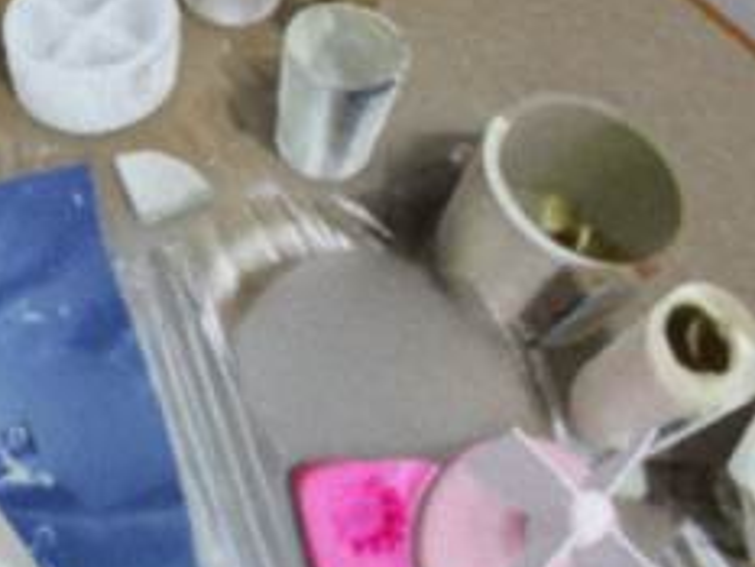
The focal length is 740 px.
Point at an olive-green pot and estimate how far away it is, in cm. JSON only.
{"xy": [571, 264], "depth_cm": 26.7}
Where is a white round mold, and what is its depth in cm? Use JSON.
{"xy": [63, 34], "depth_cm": 37.1}
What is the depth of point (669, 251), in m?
0.276
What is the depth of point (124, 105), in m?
0.358
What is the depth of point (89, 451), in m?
0.276
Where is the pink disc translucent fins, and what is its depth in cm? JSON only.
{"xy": [487, 523], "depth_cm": 25.1}
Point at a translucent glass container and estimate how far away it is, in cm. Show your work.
Position in the image: (354, 63)
Opposite edges: (334, 181), (349, 3)
Apparent span = √((349 − 334)² + (181 − 3)²) = 179 px
True span ≈ 8.5 cm
Distance = focal length × true span / apparent span = 740 × 8.5 / 179 = 35.1 cm
